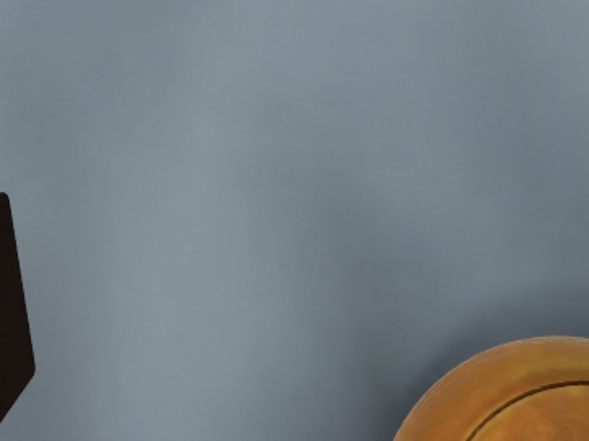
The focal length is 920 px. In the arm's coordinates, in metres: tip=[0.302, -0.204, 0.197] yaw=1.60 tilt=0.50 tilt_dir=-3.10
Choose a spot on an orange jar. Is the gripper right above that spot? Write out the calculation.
Orange jar: at (475, 402)
Spot straight below the gripper: (360, 353)
Error right in the image ≈ 0.027 m
Error up in the image ≈ -0.018 m
Image right, in the arm's axes = (cos(yaw), sin(yaw)) = (cos(1.60), sin(1.60)) = (-0.029, 1.000)
Image up, in the arm's axes = (-sin(yaw), cos(yaw)) = (-1.000, -0.029)
Move = error right * image right + error up * image up = 0.027 * (-0.029, 1.000) + (-0.018) * (-1.000, -0.029) = (0.017, 0.028) m
Goal = tip + move = (0.302, -0.204) + (0.017, 0.028) = (0.319, -0.176) m
Length of the move = sqrt(0.017^2 + 0.028^2) = 0.033 m
Lined up (within 0.02 m)? 0.033 >= 0.02, so no
